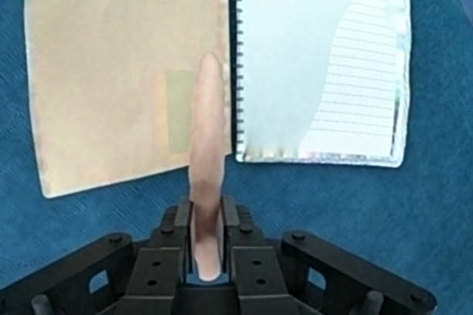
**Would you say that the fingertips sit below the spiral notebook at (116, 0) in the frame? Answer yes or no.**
yes

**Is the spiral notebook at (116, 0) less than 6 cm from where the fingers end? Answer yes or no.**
no

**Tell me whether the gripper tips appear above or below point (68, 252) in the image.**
above

